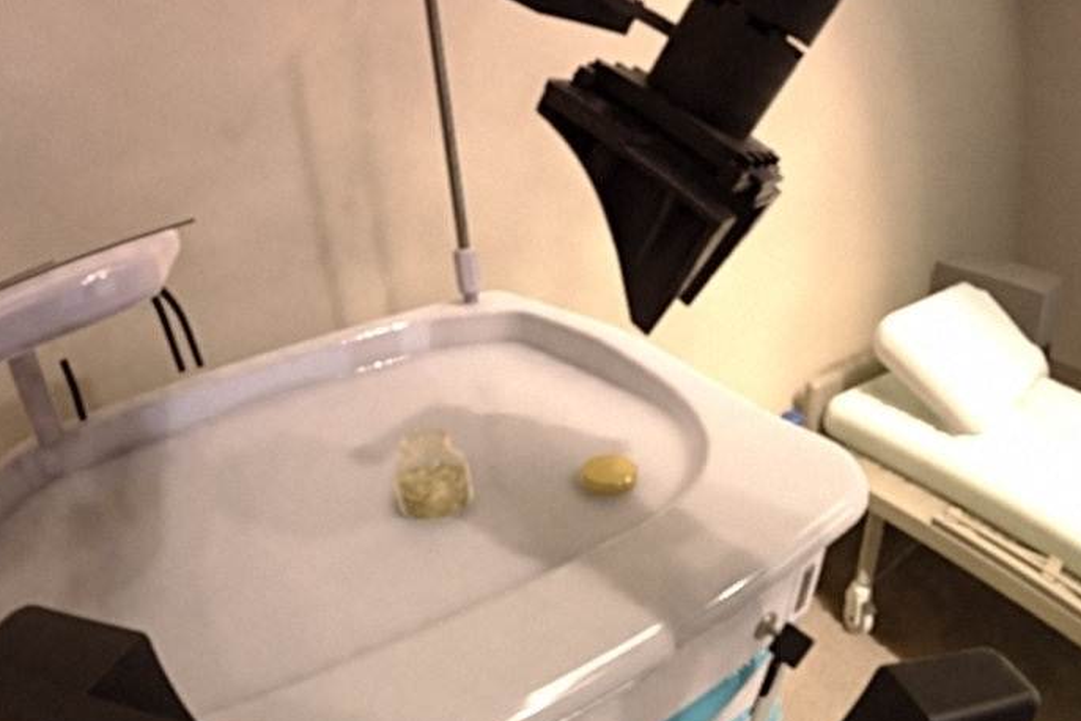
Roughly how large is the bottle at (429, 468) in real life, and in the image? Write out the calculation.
True size: about 6.0 cm
Endpoints: (421, 426), (440, 519)
Size in pixels = sqrt((440 - 421)^2 + (519 - 426)^2) = 95 px
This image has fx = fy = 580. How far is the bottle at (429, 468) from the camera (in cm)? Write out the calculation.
Distance from the camera = focal length * true size / size in pixels = 580 * 6.0 / 95 = 36.6 cm
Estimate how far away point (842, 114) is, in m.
1.122
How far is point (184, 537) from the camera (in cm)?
36.7
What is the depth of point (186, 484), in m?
0.437
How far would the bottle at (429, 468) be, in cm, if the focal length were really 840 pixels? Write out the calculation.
Distance from the camera = focal length * true size / size in pixels = 840 * 6.0 / 95 = 53.1 cm
